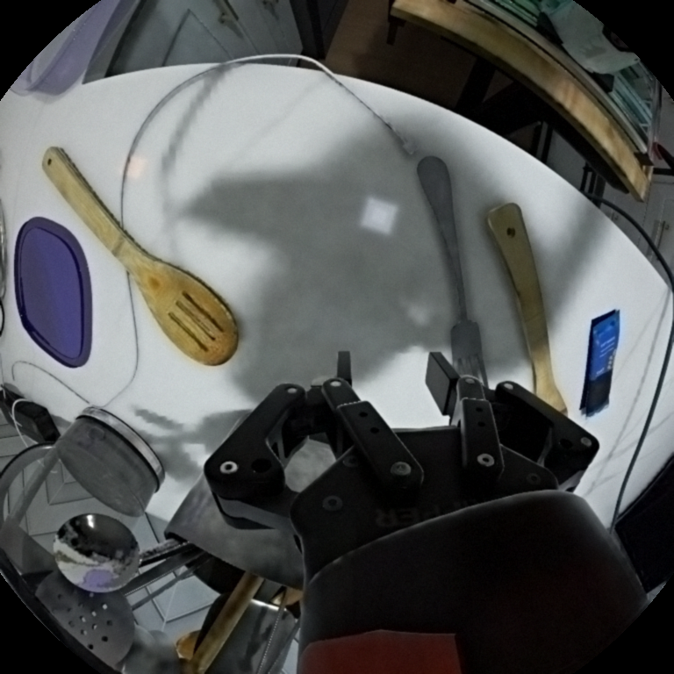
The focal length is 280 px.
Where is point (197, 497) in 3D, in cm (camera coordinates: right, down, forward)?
(-9.2, 10.6, 15.0)

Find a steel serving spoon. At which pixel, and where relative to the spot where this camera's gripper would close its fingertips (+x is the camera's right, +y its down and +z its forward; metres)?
[106,558], offset (-0.186, 0.132, -0.066)

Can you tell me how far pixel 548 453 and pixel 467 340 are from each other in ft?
0.478

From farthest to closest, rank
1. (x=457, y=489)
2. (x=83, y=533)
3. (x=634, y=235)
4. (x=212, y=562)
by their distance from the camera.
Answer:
(x=634, y=235)
(x=212, y=562)
(x=83, y=533)
(x=457, y=489)

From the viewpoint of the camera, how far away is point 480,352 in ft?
0.708

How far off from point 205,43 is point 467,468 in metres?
0.616

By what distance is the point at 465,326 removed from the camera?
208mm

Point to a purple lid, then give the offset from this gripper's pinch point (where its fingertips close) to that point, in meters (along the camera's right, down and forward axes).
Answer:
[60,302], offset (-0.335, -0.055, 0.036)

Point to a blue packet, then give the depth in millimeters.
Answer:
[602,333], 200 millimeters

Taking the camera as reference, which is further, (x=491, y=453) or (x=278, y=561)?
(x=278, y=561)

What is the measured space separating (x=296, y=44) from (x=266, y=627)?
1.239m

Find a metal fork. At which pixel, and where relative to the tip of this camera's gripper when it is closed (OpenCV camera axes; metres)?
(467,337), offset (0.074, -0.016, 0.043)

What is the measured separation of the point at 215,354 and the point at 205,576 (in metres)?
0.183

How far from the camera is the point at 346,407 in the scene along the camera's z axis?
95mm

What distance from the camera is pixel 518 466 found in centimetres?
7.1

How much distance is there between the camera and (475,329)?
0.208m

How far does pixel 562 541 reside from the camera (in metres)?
0.024

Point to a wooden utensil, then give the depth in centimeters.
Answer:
(521, 262), 17.9 centimeters

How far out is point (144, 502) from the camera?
0.253m

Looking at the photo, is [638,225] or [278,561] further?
[638,225]

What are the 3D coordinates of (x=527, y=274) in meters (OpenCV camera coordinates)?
(0.148, -0.049, 0.183)

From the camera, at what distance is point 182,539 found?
0.131m
